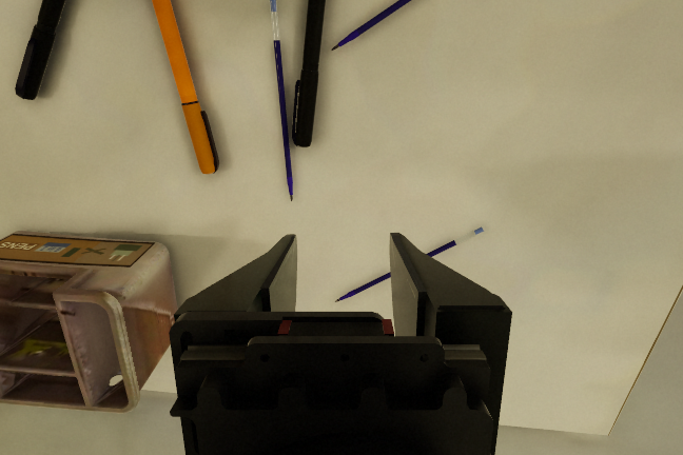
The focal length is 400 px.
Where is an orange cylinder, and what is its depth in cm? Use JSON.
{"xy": [203, 129], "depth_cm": 27.4}
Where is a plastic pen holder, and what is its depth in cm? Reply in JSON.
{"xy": [106, 302], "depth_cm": 24.5}
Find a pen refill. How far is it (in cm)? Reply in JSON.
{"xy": [273, 15], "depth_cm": 24.6}
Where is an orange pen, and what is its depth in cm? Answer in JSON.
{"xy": [167, 10], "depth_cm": 24.3}
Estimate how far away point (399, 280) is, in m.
0.16
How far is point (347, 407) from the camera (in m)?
0.10
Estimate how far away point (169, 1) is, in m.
0.24
